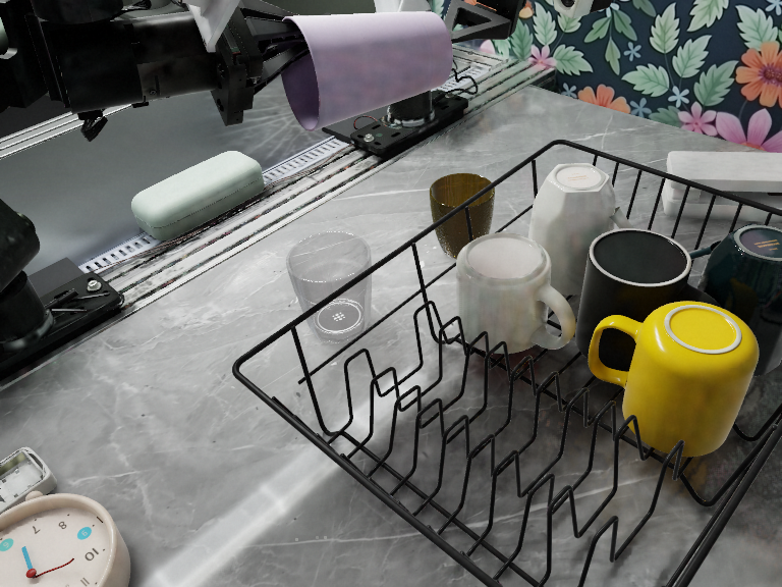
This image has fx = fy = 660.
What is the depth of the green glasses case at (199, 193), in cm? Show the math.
True span ≈ 17.4 cm
Opposite edges: (137, 224), (259, 165)
Apparent span = √((259 − 137)² + (224 − 165)²) = 136 px
Depth = focal length × true span ÷ apparent span = 660 × 17.4 ÷ 136 = 84.4 cm
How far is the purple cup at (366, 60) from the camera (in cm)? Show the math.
True span ≈ 7.4 cm
Opposite edges: (364, 13), (369, 111)
Apparent span = √((369 − 364)² + (111 − 13)²) = 98 px
Depth = focal length × true span ÷ apparent span = 660 × 7.4 ÷ 98 = 49.8 cm
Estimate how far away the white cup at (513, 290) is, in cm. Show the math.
True span ≈ 11.1 cm
Opposite edges: (508, 232), (519, 351)
Apparent span = √((519 − 508)² + (351 − 232)²) = 120 px
Depth = focal length × true span ÷ apparent span = 660 × 11.1 ÷ 120 = 61.0 cm
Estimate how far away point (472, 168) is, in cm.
92.6
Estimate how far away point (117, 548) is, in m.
0.48
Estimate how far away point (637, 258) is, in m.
0.55
